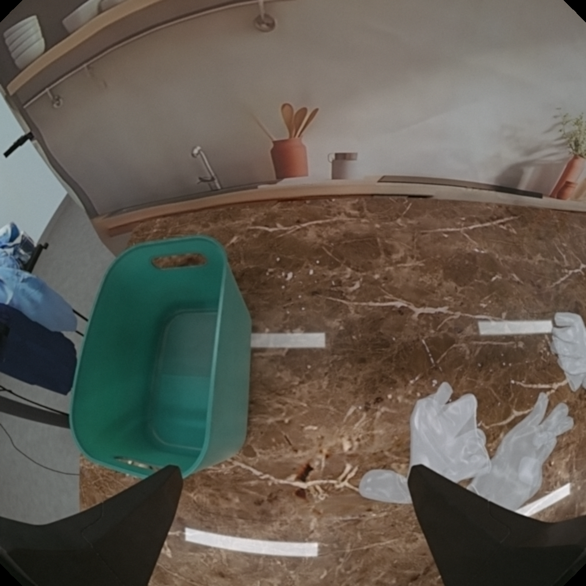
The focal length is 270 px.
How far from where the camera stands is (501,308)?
0.358 m

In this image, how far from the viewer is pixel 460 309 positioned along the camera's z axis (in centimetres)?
36.7

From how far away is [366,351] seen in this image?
13.92 inches

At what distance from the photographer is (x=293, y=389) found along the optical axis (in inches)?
13.33

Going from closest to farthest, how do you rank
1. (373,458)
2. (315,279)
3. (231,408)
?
(231,408) < (373,458) < (315,279)

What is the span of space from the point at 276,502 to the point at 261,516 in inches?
1.10

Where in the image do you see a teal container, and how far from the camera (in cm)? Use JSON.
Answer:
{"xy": [147, 354], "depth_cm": 35.1}

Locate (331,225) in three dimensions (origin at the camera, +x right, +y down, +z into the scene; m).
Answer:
(0.068, -0.118, 0.468)

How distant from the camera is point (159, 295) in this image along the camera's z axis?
1.213ft

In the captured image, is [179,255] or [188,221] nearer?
[179,255]

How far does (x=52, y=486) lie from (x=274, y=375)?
166.3cm

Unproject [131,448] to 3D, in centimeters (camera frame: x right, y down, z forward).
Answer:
(-19.1, 18.4, 24.9)

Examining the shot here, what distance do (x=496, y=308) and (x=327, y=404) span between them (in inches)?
12.17

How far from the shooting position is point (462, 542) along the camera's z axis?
0.043m

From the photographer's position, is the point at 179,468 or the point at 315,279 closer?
the point at 179,468

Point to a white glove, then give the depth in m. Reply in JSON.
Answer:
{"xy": [522, 443], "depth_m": 0.246}

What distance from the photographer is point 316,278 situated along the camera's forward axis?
418 mm

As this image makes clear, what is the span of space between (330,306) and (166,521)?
0.348 m

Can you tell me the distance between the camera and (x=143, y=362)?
0.341m
